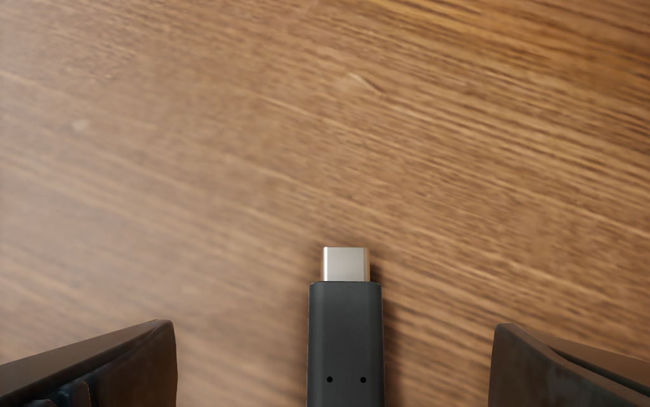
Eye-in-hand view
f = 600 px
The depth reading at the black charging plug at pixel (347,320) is 3.7 inches.
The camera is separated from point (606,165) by 4.5 inches.
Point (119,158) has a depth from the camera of 4.5 inches.
